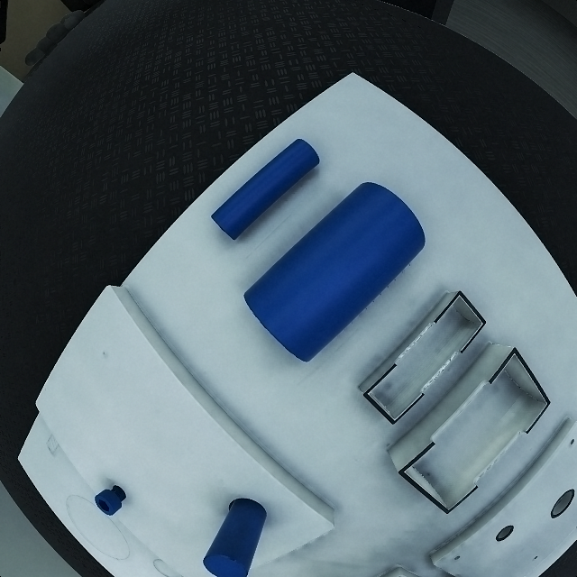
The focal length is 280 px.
If you measured straight from the thin blue rod at pixel (293,170) to the large blue cylinder at pixel (357,251) with a ruler, what would you get in inches?
=> 1.9
How far from the camera would you say the blue peg at pixel (236,554) is in inches?
=> 2.5
So how far away from us is the large blue cylinder at pixel (357,251) in this picture in inches?
=> 3.1
Is the spot at (188,186) nearer the camera than the thin blue rod at pixel (293,170), or is it the reverse?
=> thin blue rod at pixel (293,170)
Kindly provide the distance between the blue peg at pixel (236,554) and the spot at (188,186). (in inches)
=> 6.3
